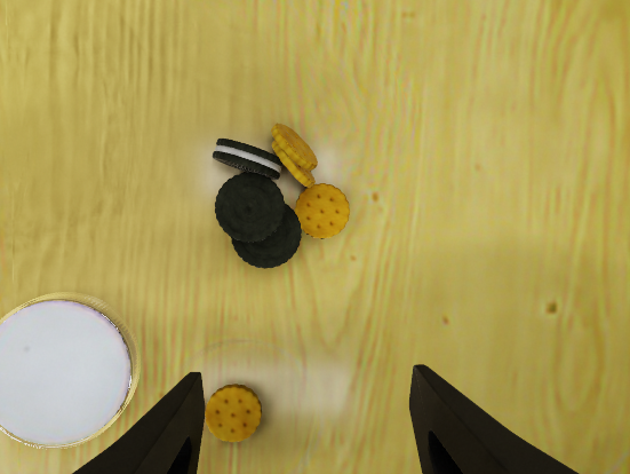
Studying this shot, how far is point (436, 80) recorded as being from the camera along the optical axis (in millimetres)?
269

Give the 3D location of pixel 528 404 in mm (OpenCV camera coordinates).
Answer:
(140, 109, 294)

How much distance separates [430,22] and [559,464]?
266 mm

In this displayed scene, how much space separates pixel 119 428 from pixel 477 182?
272mm

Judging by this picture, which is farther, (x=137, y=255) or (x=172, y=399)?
(x=137, y=255)

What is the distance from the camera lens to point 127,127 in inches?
9.61

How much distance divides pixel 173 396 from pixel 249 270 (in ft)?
0.56

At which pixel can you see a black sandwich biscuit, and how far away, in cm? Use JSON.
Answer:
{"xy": [238, 211], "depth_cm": 23.5}

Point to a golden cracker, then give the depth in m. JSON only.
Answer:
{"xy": [239, 409], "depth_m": 0.261}

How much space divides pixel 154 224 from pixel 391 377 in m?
0.18

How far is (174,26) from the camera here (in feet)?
0.80

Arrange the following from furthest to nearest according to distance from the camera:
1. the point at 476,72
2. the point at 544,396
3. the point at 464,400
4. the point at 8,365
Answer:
the point at 544,396
the point at 476,72
the point at 8,365
the point at 464,400

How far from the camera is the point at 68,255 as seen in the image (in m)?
0.24

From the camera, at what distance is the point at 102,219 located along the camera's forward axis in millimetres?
246

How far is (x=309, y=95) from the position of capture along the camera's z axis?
0.26 m

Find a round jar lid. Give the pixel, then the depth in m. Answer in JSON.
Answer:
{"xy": [69, 392], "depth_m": 0.239}

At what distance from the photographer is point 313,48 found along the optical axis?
25.7 cm

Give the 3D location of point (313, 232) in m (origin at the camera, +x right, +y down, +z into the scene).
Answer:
(-0.001, -0.003, 0.260)

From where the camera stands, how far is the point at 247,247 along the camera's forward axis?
0.815 ft

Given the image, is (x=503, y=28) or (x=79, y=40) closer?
(x=79, y=40)
